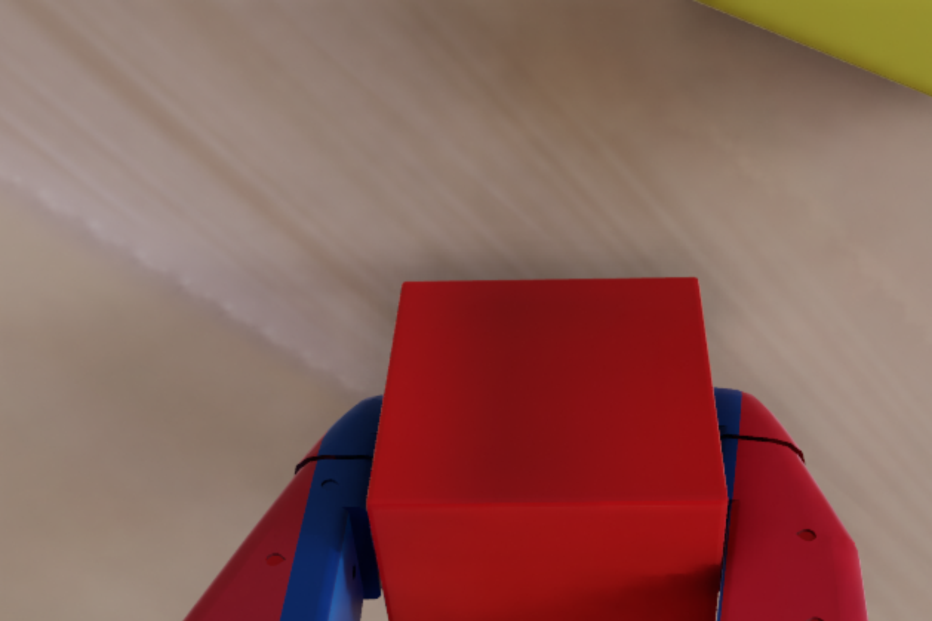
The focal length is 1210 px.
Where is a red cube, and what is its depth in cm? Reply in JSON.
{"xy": [519, 529], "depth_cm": 10.3}
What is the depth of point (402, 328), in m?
0.118
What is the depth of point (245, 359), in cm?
15.5
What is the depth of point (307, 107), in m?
0.131
